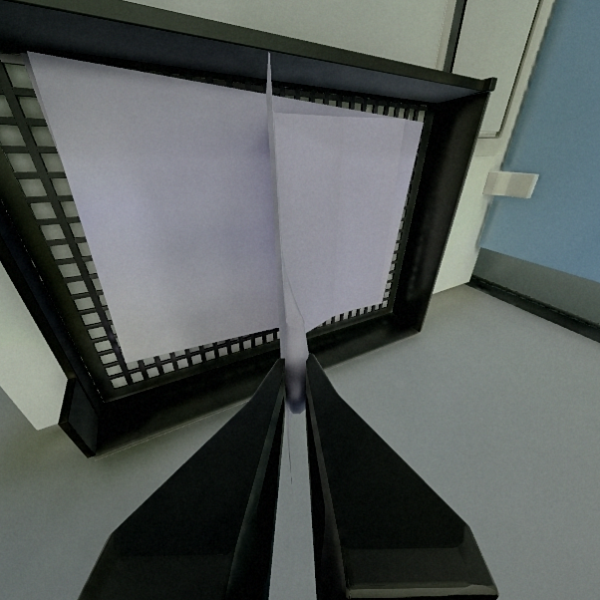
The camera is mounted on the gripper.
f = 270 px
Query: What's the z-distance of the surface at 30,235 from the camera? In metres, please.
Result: 0.178 m
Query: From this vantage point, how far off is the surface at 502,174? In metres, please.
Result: 0.354 m
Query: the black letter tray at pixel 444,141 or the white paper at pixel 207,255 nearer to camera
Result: The white paper
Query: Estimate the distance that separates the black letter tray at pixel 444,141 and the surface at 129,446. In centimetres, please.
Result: 41.3 cm
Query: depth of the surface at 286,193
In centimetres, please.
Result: 22.1 cm
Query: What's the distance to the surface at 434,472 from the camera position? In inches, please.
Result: 8.6 in
